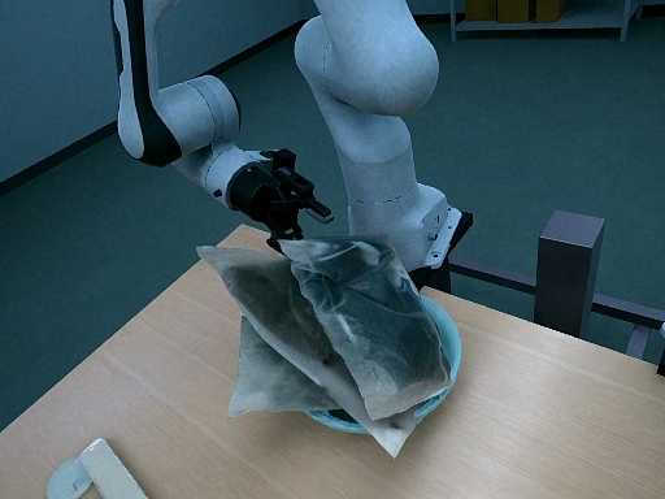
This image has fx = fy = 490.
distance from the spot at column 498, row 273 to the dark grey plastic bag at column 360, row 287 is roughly 43.1 inches
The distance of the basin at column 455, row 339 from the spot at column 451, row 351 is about 0.6 inches.
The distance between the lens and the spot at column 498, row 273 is 62.2 inches.
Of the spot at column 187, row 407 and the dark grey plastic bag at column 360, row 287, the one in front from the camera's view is the dark grey plastic bag at column 360, row 287.
